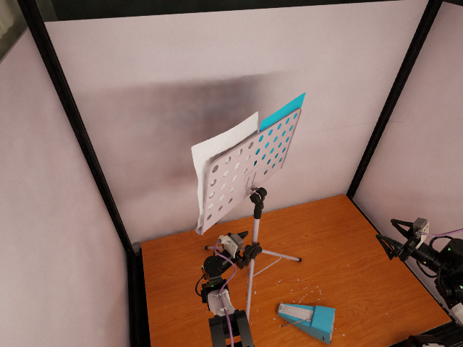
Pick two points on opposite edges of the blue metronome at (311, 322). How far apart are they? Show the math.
True size ~ 18.9 cm
Endpoints: (282, 317), (333, 326)
Size in the image = sqrt((333 - 282)**2 + (326 - 317)**2) = 52 px
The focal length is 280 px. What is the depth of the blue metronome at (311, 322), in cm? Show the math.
Distance = focal length * true size / size in the image = 280 * 18.9 / 52 = 101.8 cm
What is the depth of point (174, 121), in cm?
98.3
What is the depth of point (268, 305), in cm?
111.5
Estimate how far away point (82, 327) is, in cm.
65.2
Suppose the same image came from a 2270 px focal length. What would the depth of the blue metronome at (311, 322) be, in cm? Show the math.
Distance = focal length * true size / size in the image = 2270 * 18.9 / 52 = 825.1 cm
